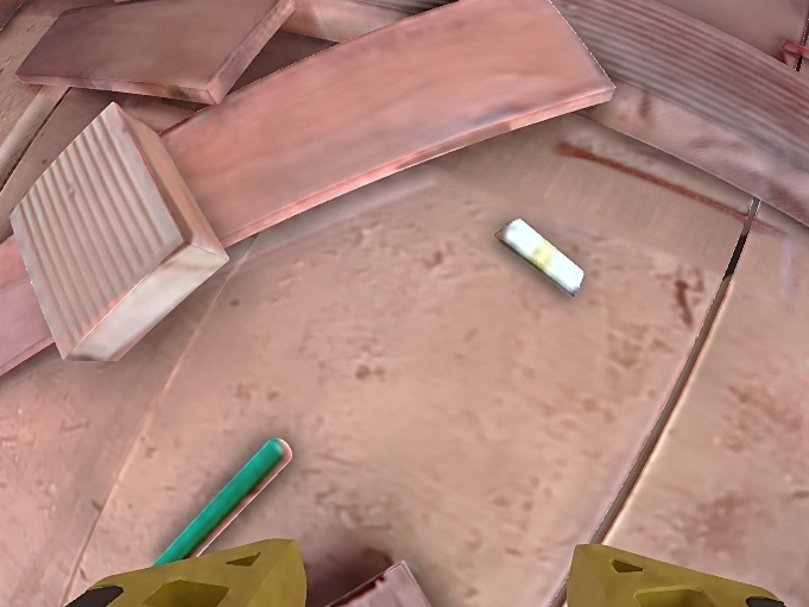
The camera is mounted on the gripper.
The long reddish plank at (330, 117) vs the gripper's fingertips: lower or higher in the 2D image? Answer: higher
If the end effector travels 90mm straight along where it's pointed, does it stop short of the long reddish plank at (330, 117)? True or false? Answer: true
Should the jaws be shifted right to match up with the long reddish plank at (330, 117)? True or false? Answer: false
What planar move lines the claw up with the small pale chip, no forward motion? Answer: 44mm right, 14mm up
